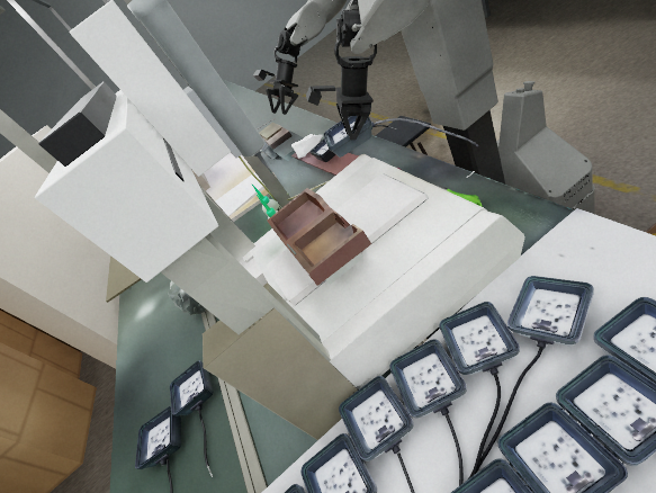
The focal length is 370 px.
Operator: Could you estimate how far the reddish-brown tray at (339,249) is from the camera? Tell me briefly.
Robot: Its depth is about 66.5 cm.
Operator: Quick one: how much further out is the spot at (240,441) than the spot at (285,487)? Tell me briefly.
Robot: 12.2 cm behind.
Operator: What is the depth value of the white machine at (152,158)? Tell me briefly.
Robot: Maybe 37.7 cm.
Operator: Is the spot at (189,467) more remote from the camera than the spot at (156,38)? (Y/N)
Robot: Y
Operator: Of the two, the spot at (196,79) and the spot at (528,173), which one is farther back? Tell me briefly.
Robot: The farther one is the spot at (528,173).
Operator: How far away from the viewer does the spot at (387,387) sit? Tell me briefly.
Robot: 64.2 cm, roughly.
